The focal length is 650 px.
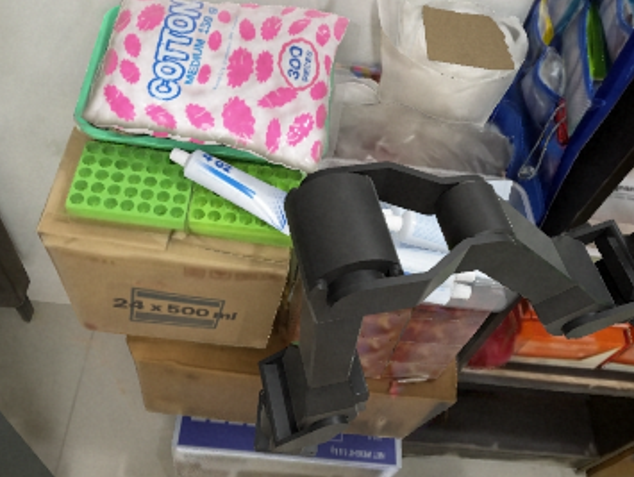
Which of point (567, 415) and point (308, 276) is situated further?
point (567, 415)

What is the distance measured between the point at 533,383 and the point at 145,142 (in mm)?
818

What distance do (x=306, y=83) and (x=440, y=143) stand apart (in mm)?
189

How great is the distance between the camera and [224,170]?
0.78 meters

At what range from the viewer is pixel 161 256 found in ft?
2.57

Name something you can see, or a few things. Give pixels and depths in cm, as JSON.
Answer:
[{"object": "green rack", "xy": [99, 199], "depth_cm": 77.0}, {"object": "brown shipping carton", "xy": [220, 301], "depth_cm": 88.4}, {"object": "white bag", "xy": [458, 83], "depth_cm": 77.9}]

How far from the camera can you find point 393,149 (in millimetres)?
835

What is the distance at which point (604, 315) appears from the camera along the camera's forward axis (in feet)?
1.67

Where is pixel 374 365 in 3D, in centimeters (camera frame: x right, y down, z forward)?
(8.6, 19.0, 99.0)

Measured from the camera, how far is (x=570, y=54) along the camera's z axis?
2.419 ft

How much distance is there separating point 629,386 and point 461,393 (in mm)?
452

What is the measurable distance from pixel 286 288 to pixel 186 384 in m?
0.23

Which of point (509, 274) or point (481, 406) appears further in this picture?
point (481, 406)

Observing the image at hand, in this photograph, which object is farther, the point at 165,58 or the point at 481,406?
the point at 481,406

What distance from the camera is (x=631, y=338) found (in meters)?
1.14

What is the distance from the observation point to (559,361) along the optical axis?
3.930 ft

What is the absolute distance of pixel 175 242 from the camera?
2.599ft

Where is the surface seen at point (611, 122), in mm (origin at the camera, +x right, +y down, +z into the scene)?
(313, -124, 689)
